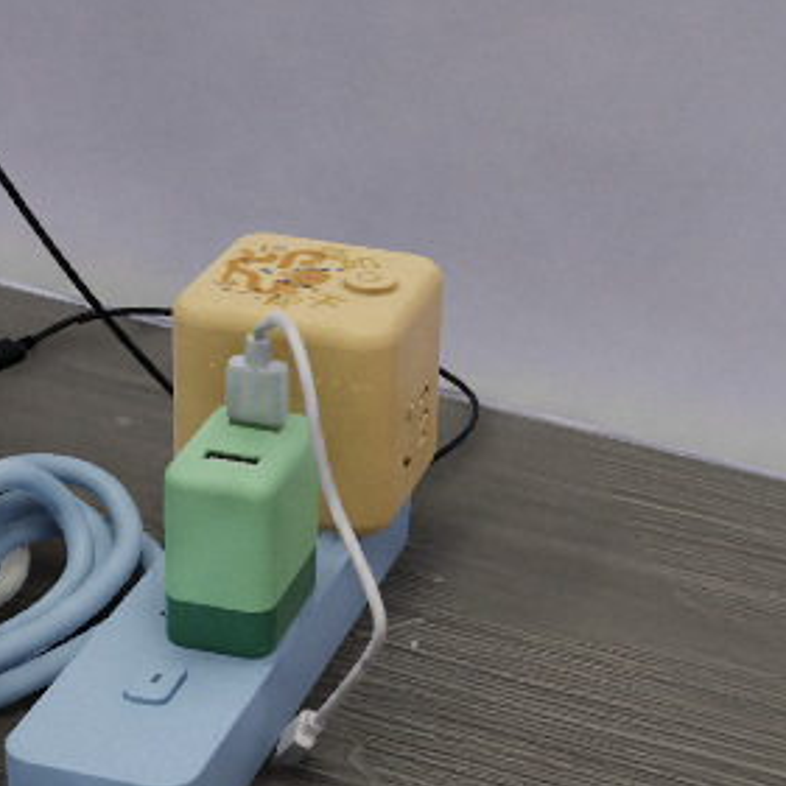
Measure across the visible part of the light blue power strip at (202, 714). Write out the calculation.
Real span ≈ 4.9 cm
Endpoints: (88, 640), (268, 757)
Span in pixels = √((268 - 88)² + (757 - 640)²) = 215 px
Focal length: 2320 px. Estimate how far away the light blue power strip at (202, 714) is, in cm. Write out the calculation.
Depth = focal length × real span / span in pixels = 2320 × 4.9 / 215 = 52.9 cm
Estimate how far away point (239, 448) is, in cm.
52.1
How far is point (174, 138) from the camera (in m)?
0.790
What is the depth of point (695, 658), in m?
0.600
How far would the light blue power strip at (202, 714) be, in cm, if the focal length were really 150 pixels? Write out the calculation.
Depth = focal length × real span / span in pixels = 150 × 4.9 / 215 = 3.4 cm
